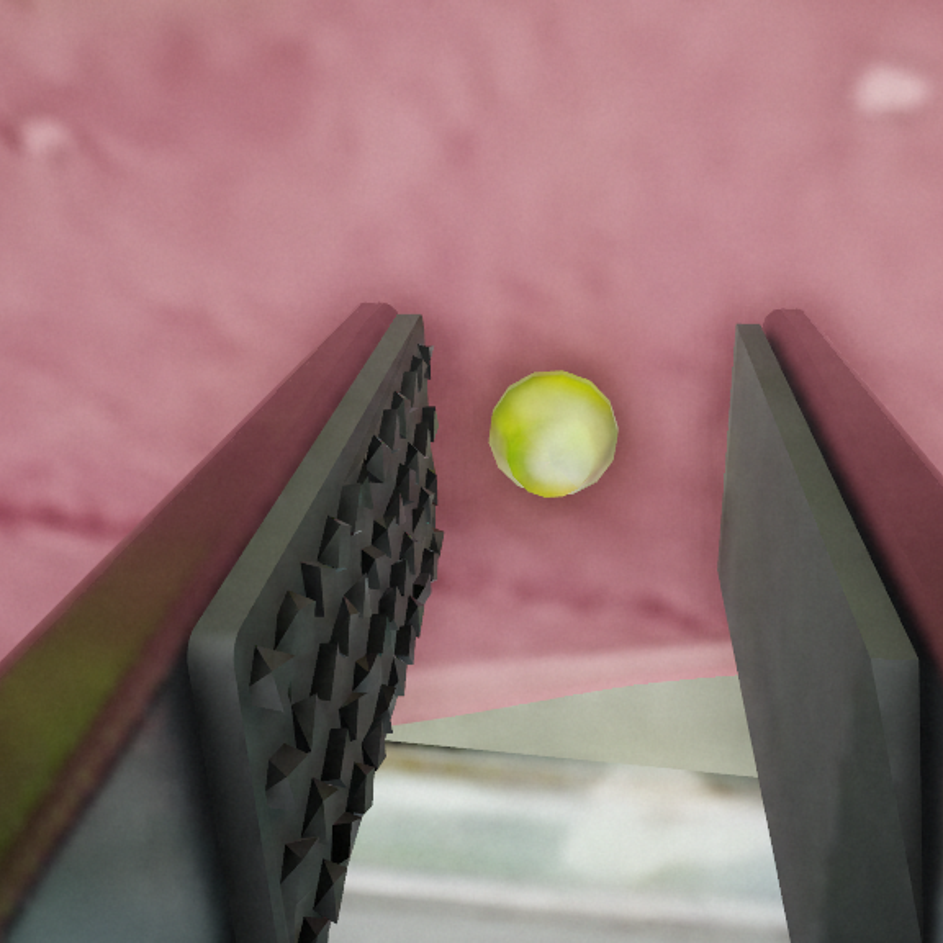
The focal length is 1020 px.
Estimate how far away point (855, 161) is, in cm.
9.2
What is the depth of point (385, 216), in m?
0.09
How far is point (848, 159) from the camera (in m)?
0.09
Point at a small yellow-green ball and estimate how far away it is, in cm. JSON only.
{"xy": [549, 415], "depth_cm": 9.5}
